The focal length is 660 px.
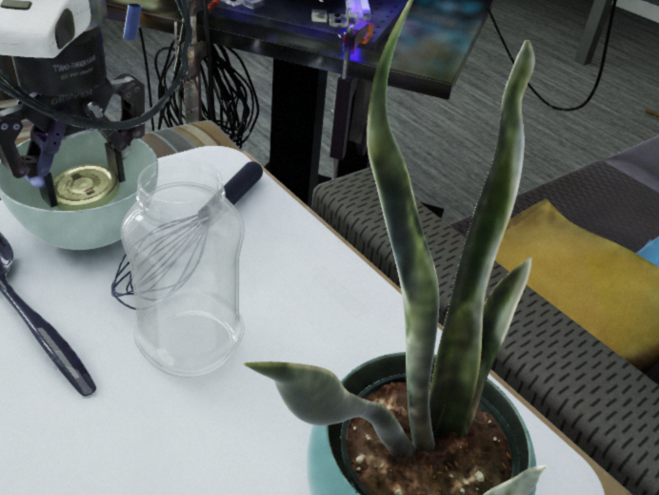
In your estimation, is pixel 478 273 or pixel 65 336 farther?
pixel 65 336

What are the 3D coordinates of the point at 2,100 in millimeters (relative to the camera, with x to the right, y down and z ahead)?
(-689, -309, 1386)

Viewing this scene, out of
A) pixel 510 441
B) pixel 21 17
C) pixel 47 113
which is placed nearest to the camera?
pixel 510 441

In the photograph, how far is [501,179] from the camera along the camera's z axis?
0.35 meters

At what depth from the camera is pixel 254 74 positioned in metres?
2.54

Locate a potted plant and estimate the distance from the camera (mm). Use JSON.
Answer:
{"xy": [377, 452], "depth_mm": 394}

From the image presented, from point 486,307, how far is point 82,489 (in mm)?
307

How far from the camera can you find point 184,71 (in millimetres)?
575

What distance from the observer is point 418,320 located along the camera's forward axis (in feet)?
1.09

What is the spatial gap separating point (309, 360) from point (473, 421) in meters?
0.19

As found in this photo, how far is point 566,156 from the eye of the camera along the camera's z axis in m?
2.27

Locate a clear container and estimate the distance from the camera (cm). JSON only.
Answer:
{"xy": [198, 330], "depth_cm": 50.5}

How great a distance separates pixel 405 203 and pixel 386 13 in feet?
2.67

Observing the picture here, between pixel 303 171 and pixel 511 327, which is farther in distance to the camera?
pixel 303 171

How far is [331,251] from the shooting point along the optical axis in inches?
27.03

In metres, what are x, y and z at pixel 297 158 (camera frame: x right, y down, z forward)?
(-0.058, -0.162, 1.197)

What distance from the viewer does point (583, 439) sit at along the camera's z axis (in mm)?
616

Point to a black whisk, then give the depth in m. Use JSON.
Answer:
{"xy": [241, 182], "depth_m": 0.726}

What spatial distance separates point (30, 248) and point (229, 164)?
24.8 centimetres

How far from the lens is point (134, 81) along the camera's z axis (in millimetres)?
622
